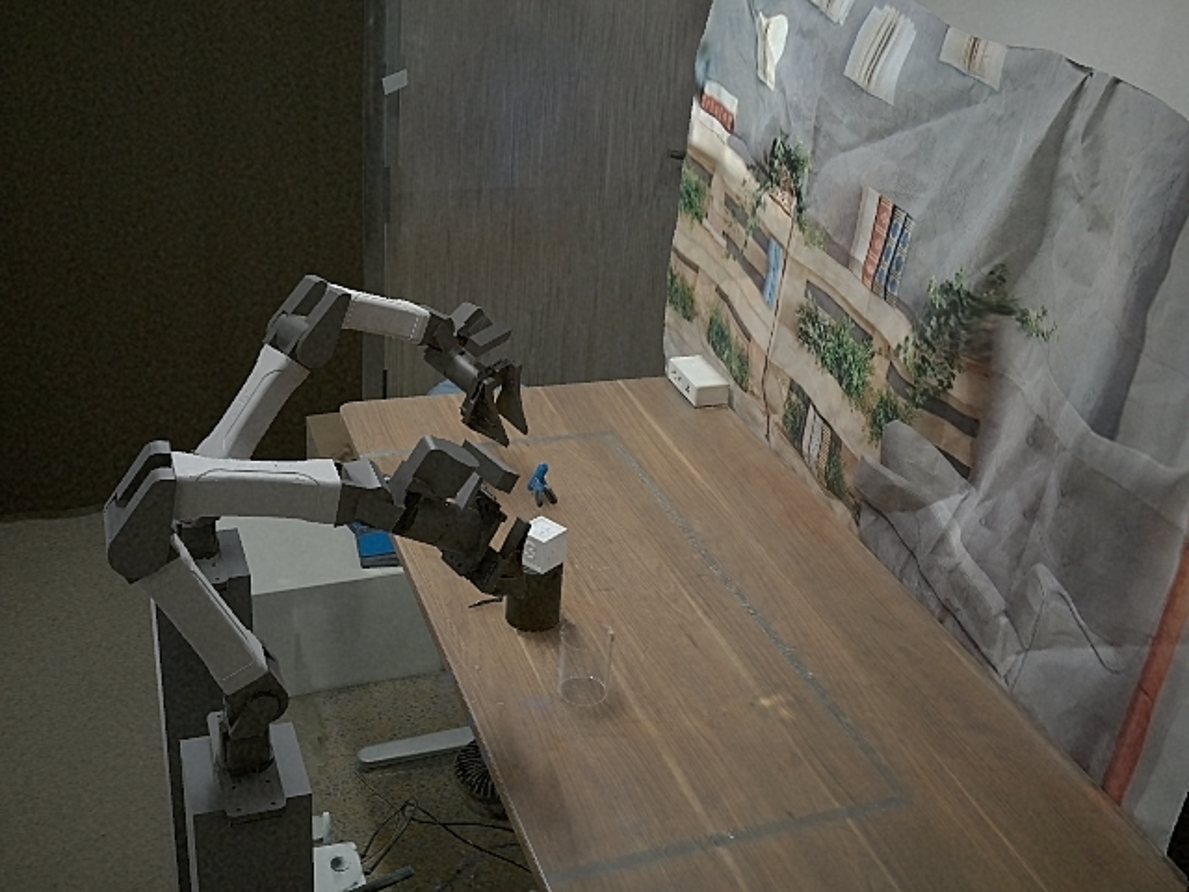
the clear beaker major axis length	0.1 metres
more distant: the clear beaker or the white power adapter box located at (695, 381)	The white power adapter box
